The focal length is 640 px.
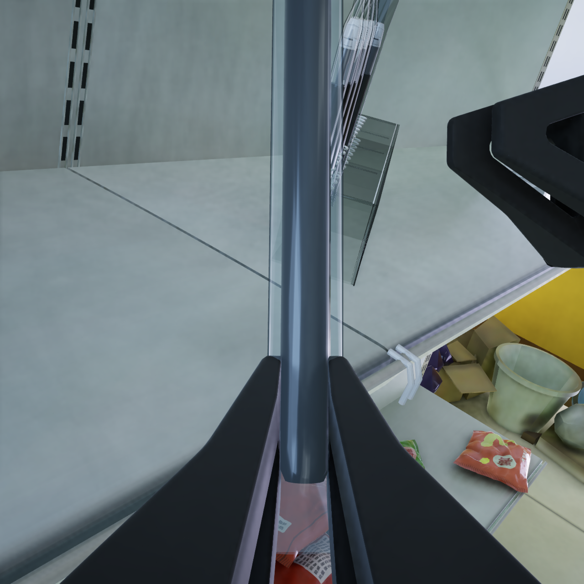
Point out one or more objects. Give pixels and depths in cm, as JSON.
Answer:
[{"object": "red crisp bag", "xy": [478, 454], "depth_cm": 112.9}]

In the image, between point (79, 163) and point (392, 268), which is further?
point (79, 163)

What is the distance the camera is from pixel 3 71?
381 millimetres

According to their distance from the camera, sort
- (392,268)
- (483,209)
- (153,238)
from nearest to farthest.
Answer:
(153,238)
(392,268)
(483,209)

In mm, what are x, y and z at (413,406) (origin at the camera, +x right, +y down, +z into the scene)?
(240, 226, 1263)

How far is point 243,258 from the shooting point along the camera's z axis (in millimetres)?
366

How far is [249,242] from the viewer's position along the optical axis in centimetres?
39.0

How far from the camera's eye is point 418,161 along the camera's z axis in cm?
75.1

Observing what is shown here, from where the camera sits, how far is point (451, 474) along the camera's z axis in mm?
1102

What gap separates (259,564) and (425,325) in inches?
10.23

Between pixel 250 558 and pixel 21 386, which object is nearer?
pixel 250 558

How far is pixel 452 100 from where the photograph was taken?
860mm

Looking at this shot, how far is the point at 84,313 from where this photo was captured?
0.272m

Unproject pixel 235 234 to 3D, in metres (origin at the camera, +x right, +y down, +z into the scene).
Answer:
(-0.035, -0.035, 0.396)

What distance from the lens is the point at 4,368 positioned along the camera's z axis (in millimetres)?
227

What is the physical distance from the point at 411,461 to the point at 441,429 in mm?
1195

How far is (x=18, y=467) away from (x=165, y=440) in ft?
0.152

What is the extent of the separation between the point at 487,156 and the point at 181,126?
359 millimetres
